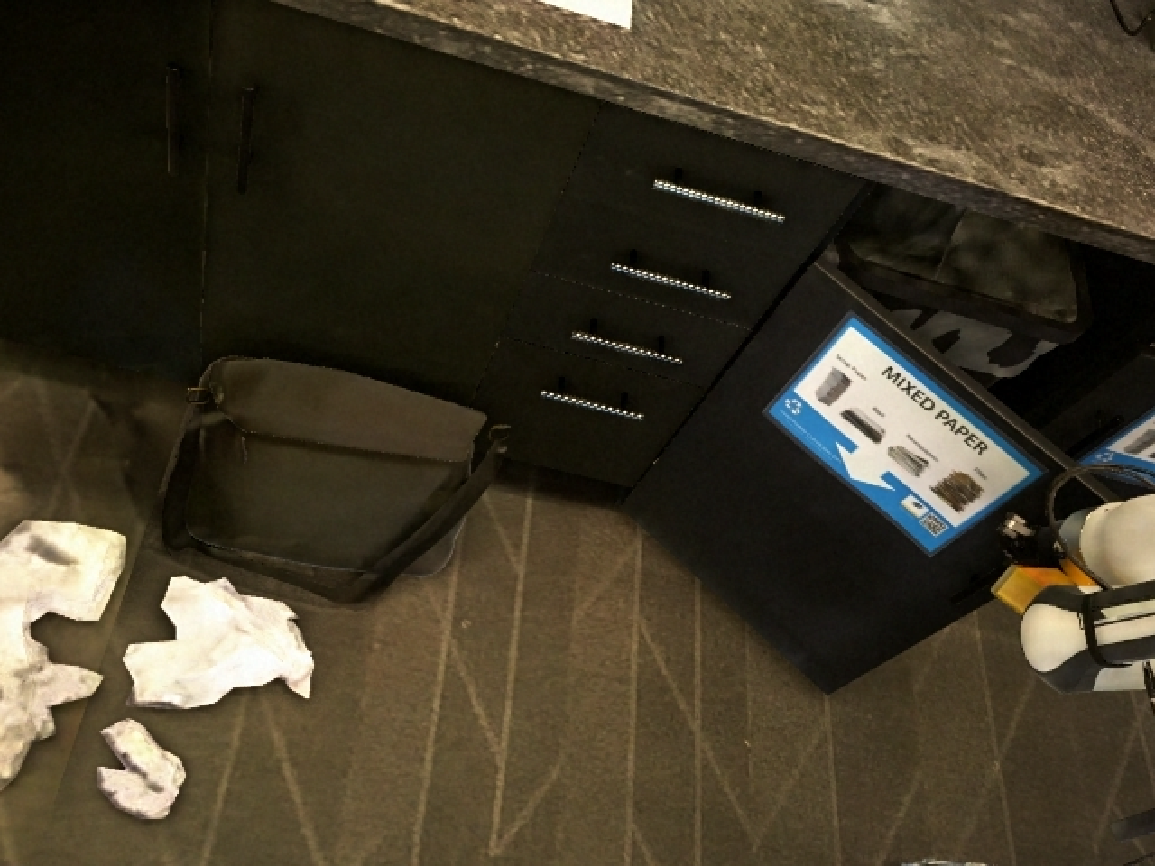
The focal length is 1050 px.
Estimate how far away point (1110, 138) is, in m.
1.230
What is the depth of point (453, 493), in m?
1.556
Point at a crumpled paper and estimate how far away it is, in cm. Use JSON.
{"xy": [258, 639], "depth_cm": 147.6}
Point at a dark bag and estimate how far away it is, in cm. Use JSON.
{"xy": [275, 446], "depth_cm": 150.5}
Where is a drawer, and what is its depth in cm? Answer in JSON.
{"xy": [636, 271], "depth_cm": 125.2}
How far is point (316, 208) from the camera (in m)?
1.268
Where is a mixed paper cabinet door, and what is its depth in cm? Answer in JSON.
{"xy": [818, 551], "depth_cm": 153.1}
